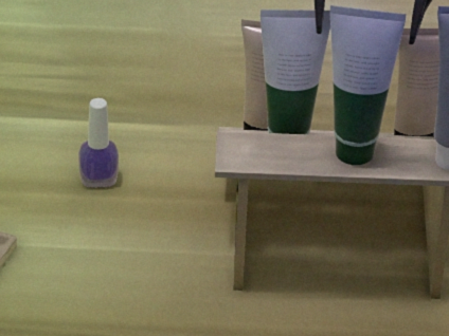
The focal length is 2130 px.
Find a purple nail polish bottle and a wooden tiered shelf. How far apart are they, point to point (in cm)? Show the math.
Purple nail polish bottle: at (97, 164), depth ≈ 172.5 cm
Wooden tiered shelf: at (268, 150), depth ≈ 158.5 cm
Difference in the image plane ≈ 12.4 cm
Depth difference = 172.5 − 158.5 = 14.0 cm
Straight-line distance = √(difference in the image plane² + depth difference²) = √(12.4² + 14.0²) = 18.7 cm
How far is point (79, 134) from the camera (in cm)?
179.8
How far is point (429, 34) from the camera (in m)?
1.629
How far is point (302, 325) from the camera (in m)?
1.613
